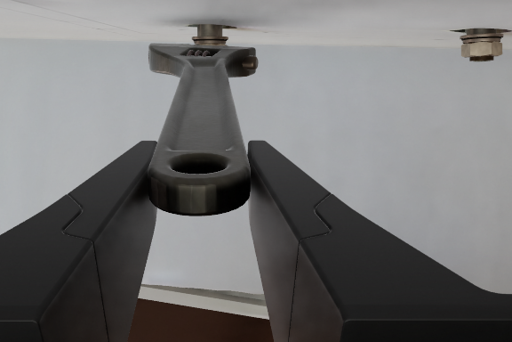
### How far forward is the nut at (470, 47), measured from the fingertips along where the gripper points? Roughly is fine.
Roughly 14 cm.

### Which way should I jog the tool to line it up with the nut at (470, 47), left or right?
Right.

